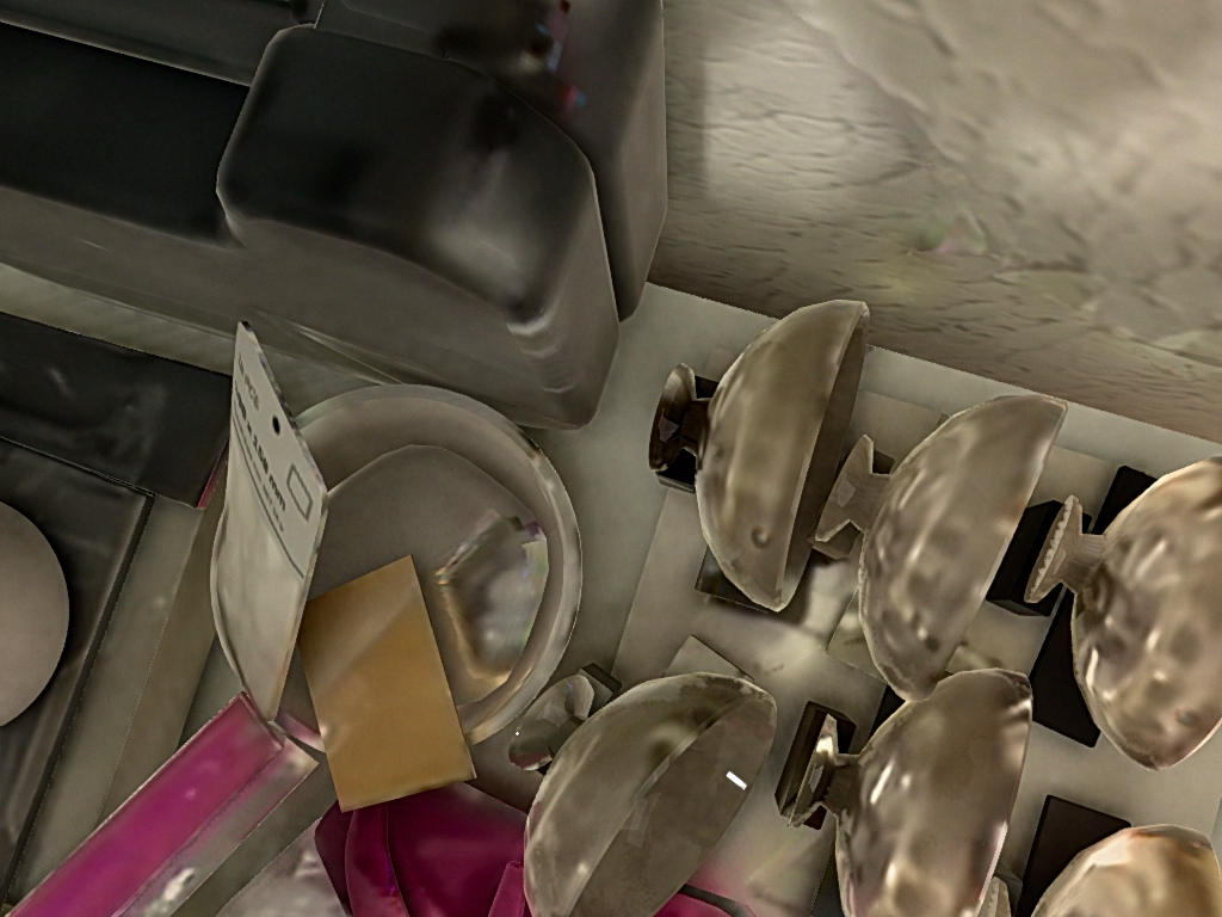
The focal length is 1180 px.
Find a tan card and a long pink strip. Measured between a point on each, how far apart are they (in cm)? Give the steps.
Tan card: pixel (371, 705), depth ≈ 37.4 cm
Long pink strip: pixel (147, 832), depth ≈ 37.3 cm
Offset in the image plane ≈ 8.2 cm
Depth offset = 37.4 − 37.3 = 0.1 cm
Straight-line distance = √(offset in the image plane² + depth offset²) = √(8.2² + 0.1²) = 8.2 cm
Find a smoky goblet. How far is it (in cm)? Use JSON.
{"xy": [655, 762], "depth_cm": 31.7}
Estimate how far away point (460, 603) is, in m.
0.38
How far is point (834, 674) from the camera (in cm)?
42.0
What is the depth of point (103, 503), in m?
0.40
